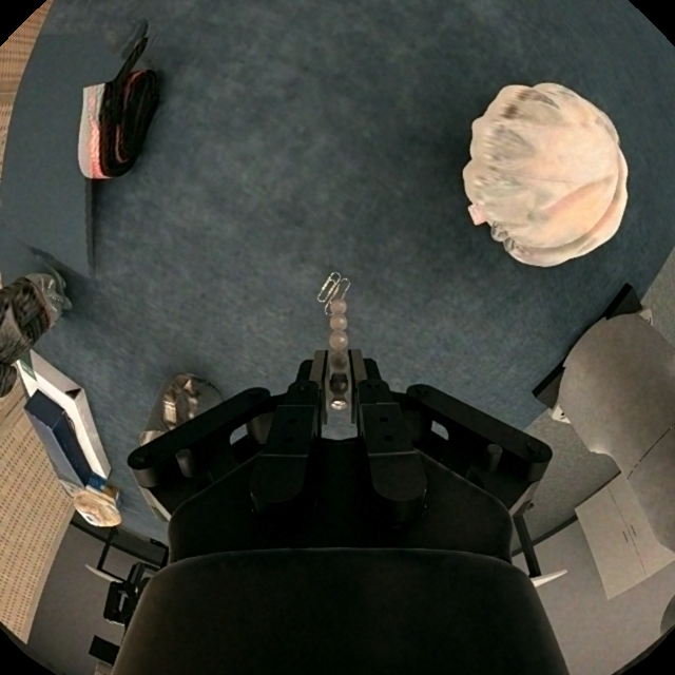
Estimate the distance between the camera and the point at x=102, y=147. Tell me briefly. Depth: 0.128 m.
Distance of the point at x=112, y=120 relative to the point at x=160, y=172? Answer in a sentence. The distance is about 0.063 m.
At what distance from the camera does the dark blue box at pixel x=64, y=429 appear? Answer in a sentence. The camera is 0.307 m from the dark blue box at pixel x=64, y=429.
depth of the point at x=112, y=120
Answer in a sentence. Its depth is about 0.122 m.
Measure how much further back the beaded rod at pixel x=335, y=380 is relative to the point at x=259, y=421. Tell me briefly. Roughly 0.047 m.
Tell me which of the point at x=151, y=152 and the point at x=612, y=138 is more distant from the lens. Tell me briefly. The point at x=151, y=152, by depth.
